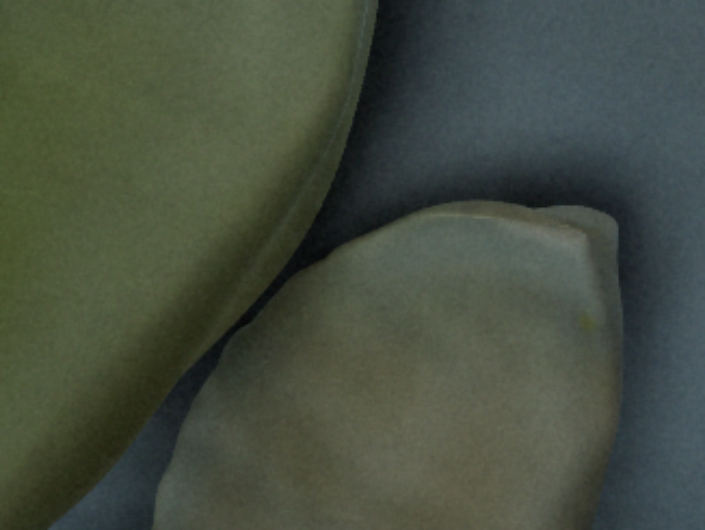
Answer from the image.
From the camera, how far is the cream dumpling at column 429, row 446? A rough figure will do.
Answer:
9cm.
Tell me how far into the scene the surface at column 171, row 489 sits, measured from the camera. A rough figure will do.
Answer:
11cm.
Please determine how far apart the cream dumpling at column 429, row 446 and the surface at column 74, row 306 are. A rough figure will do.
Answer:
3cm.
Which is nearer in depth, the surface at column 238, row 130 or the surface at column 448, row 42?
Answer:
The surface at column 238, row 130.
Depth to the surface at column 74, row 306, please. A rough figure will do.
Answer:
7cm.
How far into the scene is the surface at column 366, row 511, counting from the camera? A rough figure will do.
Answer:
9cm.
